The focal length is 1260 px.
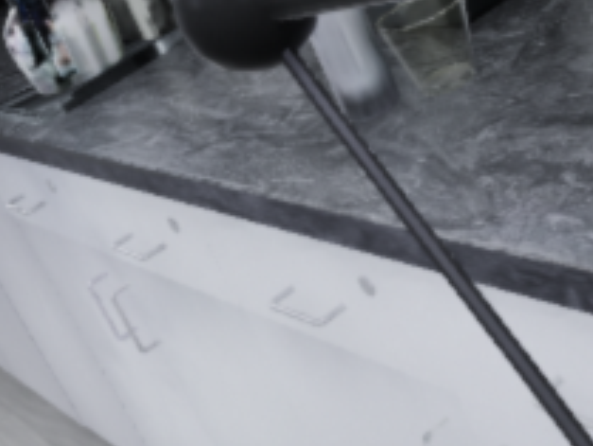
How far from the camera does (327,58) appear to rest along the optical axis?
1.21 metres

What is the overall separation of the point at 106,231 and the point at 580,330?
3.153 feet

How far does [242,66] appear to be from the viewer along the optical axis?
326 mm

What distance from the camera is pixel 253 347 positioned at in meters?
1.52

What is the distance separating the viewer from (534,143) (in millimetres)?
1023

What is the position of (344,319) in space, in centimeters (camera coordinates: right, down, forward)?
(4.7, 9.4, 123.3)

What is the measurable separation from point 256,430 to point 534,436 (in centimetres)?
71.7

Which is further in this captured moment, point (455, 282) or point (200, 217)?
point (200, 217)

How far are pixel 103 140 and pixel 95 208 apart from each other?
0.559 ft

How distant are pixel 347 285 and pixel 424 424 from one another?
16.4 cm

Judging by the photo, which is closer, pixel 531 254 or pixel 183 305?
pixel 531 254

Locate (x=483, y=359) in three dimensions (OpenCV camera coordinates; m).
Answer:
(0.155, 0.112, 1.039)

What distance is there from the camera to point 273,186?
1.19 metres

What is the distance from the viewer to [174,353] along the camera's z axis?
1823 mm

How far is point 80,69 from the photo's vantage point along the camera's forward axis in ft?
5.87

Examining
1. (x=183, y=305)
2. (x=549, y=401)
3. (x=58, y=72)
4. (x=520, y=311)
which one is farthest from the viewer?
(x=58, y=72)

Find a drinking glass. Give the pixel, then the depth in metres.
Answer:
[427, 55], 1.183 metres

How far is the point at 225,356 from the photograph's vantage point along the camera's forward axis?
1633 millimetres
